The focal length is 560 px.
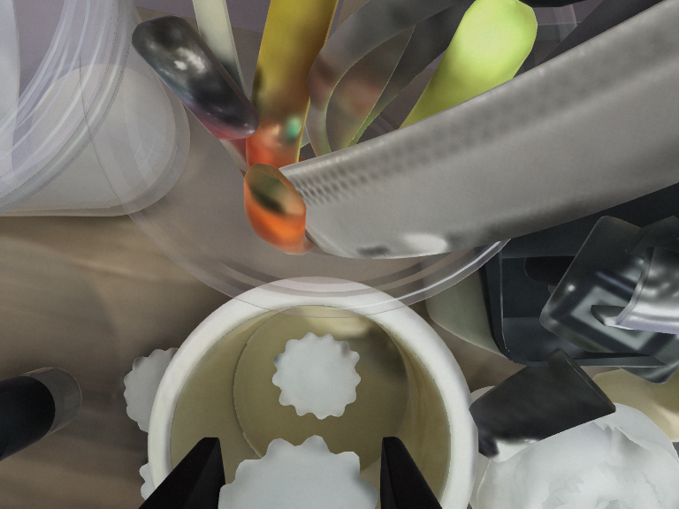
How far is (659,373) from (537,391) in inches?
0.97

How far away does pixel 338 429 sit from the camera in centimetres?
19.7

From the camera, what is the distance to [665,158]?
0.078 m

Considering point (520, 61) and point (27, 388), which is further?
point (27, 388)

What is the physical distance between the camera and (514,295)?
203 millimetres

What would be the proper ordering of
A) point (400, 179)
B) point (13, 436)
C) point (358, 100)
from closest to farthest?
point (400, 179) < point (358, 100) < point (13, 436)

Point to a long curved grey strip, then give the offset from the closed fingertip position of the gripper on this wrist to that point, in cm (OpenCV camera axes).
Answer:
[496, 150], offset (3.1, -5.5, -2.1)

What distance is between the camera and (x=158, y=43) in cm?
10.6

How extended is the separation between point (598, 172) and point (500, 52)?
1.12 inches

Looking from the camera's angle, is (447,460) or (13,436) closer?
(447,460)

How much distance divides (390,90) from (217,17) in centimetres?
3.9

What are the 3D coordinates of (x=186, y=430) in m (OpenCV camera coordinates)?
(-0.040, 0.046, 0.144)

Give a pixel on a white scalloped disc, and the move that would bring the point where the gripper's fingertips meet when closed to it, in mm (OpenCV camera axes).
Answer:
[315,360], offset (-2, -1, 91)

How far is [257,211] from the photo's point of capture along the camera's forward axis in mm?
132

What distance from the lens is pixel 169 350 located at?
20.0 cm

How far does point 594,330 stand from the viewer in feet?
0.384

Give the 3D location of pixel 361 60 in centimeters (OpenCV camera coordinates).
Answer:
(0.4, -3.9, 11.2)

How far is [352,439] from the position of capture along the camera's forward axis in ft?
0.645

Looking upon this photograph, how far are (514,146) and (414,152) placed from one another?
0.053 ft
